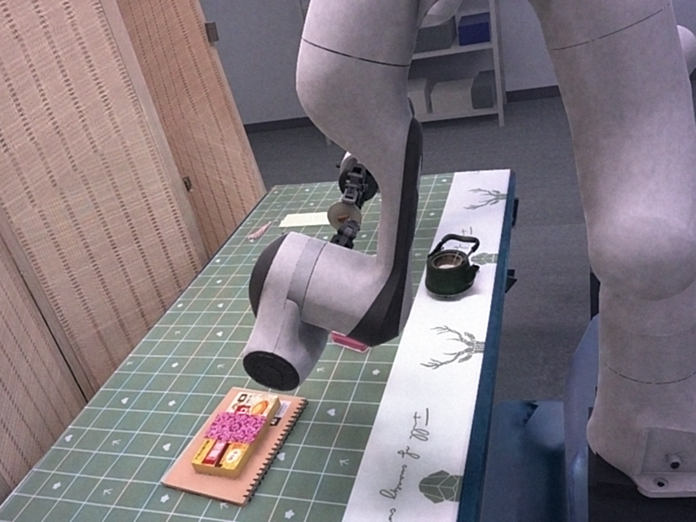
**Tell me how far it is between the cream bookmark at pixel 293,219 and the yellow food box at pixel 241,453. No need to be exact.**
Just about 84 cm.

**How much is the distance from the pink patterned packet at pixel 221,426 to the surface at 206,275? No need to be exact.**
That's roughly 58 cm.

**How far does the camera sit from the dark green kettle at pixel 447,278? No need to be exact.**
I'd estimate 118 cm.

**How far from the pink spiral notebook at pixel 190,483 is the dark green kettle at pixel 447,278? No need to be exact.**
57 cm

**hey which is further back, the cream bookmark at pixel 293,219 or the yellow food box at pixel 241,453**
The cream bookmark lies farther out.

